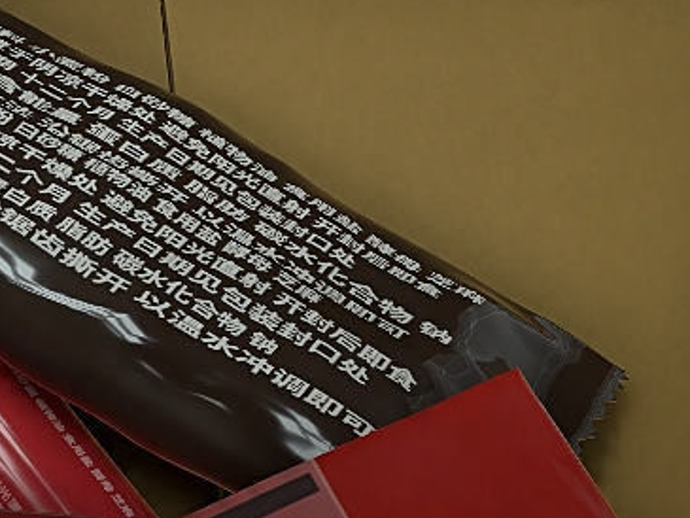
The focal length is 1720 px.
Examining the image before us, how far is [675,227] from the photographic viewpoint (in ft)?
0.762

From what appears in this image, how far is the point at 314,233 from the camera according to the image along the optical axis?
0.207 m

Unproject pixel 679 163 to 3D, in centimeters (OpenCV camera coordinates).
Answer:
(4.6, -1.3, 23.7)

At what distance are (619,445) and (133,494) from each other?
61mm

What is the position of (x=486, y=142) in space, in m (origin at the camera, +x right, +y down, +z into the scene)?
(0.019, -0.016, 0.236)

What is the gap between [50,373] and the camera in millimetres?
194

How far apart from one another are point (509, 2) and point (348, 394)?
0.263ft

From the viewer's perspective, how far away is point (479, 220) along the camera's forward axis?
0.755 feet

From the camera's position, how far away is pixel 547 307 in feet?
0.738

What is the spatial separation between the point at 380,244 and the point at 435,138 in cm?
3.0

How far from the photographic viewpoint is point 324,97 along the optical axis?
0.237 m

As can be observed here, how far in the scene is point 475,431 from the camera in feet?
0.625

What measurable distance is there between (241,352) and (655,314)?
0.204 ft

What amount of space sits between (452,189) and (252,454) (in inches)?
2.31

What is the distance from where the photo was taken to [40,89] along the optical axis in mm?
212

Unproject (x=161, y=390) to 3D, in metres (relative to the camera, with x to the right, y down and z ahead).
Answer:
(-0.020, 0.015, 0.190)

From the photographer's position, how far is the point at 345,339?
196 mm
